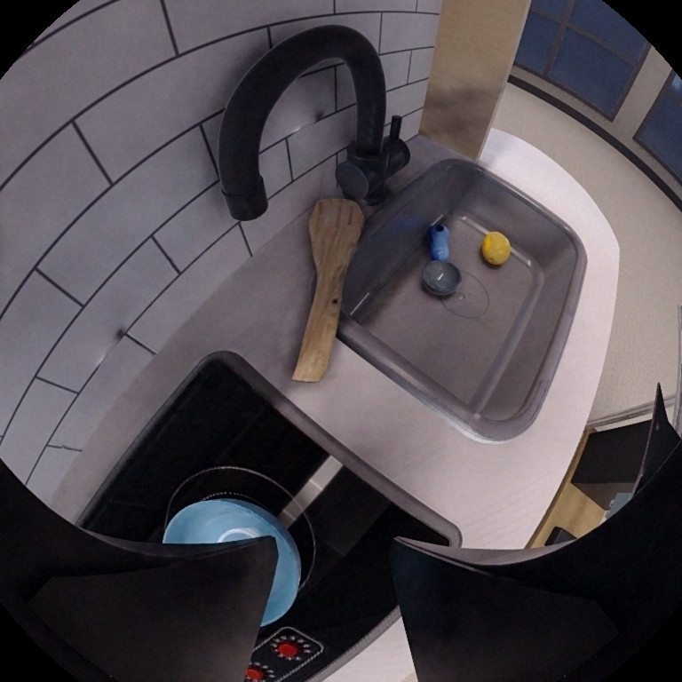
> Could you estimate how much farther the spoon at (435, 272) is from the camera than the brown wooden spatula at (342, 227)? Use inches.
2.3
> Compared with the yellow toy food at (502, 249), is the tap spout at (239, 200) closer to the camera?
yes
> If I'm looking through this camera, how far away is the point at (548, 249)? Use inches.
9.7
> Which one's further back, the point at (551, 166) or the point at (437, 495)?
point at (551, 166)
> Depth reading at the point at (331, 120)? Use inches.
6.5
